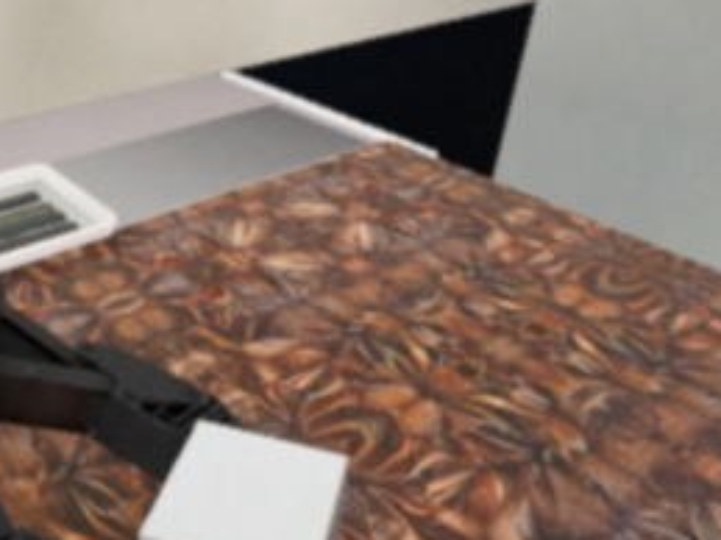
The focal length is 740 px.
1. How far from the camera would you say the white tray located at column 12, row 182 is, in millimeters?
543
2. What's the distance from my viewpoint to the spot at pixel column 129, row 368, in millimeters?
251
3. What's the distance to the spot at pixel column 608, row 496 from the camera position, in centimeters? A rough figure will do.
35
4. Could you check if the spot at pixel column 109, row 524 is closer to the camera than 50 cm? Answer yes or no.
yes
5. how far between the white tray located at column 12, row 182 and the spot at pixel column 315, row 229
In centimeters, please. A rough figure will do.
24
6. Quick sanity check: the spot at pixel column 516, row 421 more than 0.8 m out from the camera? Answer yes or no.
no
